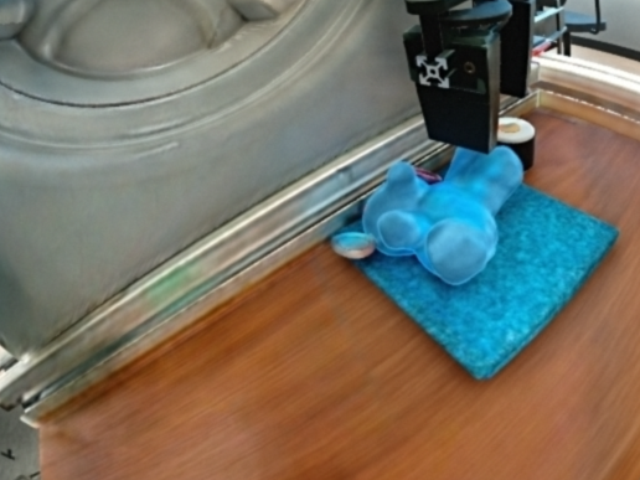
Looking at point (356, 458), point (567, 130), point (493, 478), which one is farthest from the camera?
point (567, 130)

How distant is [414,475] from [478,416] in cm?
2.9

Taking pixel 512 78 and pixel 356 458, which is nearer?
pixel 356 458

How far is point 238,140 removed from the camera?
142mm

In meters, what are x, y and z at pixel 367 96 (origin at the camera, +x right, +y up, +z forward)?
(0.024, 0.072, 0.161)

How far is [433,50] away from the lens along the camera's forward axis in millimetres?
84

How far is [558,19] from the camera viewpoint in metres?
0.265

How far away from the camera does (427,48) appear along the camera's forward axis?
8.5 centimetres

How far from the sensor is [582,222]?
0.129 metres

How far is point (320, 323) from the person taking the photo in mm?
149

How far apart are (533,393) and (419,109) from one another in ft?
0.510

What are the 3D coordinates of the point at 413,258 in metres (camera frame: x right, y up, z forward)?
(0.042, -0.008, 0.149)

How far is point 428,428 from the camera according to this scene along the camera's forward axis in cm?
10.1

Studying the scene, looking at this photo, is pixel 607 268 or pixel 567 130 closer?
pixel 607 268

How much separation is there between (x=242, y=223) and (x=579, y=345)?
0.152 meters

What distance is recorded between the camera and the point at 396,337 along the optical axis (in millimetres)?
132

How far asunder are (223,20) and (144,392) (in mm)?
234

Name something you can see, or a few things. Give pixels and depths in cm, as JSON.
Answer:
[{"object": "blue plush toy", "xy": [469, 197], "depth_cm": 13.4}]
